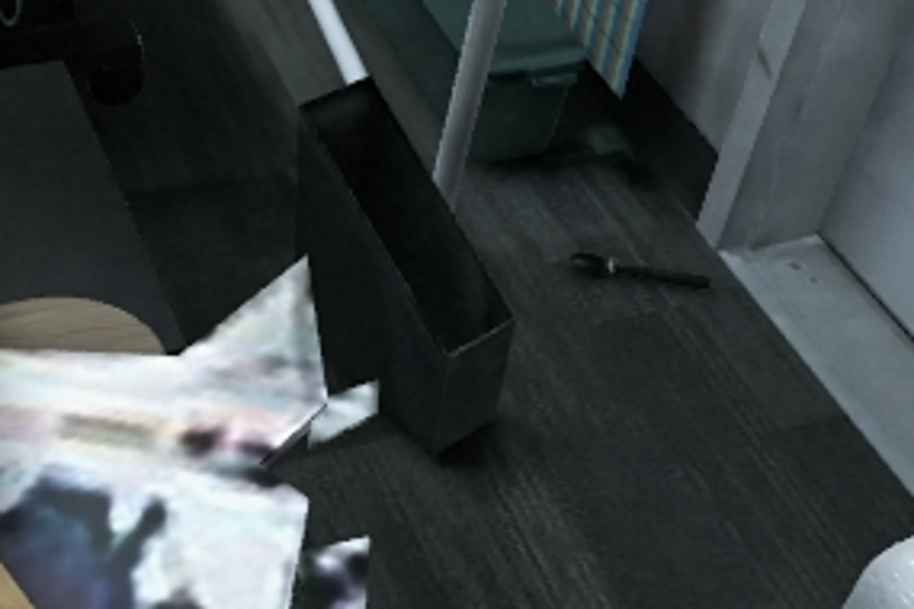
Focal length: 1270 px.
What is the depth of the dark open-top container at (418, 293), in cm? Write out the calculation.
True span ≈ 36.2 cm
Edges: (298, 131), (475, 428)
Span in pixels = √((475 − 298)² + (428 − 131)²) = 346 px
Distance from the camera = focal length × true span / span in pixels = 1270 × 36.2 / 346 = 132.9 cm
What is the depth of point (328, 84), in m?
1.79
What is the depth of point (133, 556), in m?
0.38
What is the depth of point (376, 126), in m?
1.31
